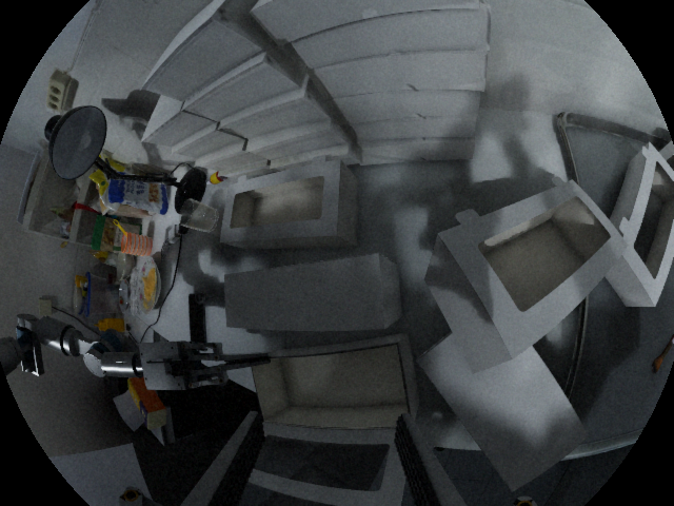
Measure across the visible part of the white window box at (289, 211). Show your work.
Actual span ≈ 14.3 cm
Endpoints: (288, 169), (290, 248)
Span in the image = √((290 - 288)² + (248 - 169)²) = 79 px
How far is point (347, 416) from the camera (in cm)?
32.6
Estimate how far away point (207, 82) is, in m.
0.22
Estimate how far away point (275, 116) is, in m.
0.29
